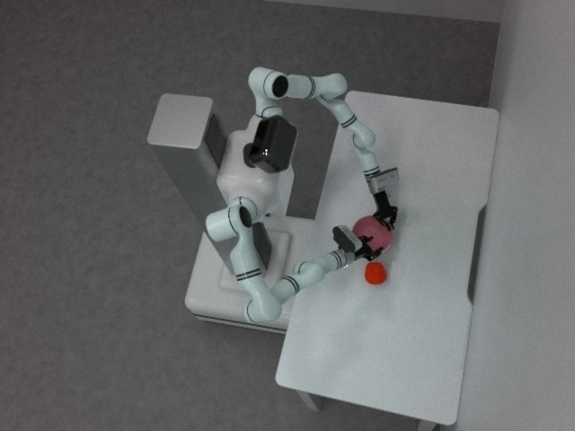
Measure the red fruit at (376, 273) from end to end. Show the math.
True size ≈ 7.7 cm
Endpoints: (364, 273), (387, 273)
Size in pixels = 387 - 364 = 23 px
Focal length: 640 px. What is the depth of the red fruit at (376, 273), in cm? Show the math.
Distance from the camera = focal length · true size / size in pixels = 640 · 7.7 / 23 = 214.3 cm
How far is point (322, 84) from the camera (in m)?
2.037
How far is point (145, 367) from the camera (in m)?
2.995
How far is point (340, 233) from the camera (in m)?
1.920
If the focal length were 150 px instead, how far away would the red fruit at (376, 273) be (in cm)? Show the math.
Distance from the camera = focal length · true size / size in pixels = 150 · 7.7 / 23 = 50.2 cm
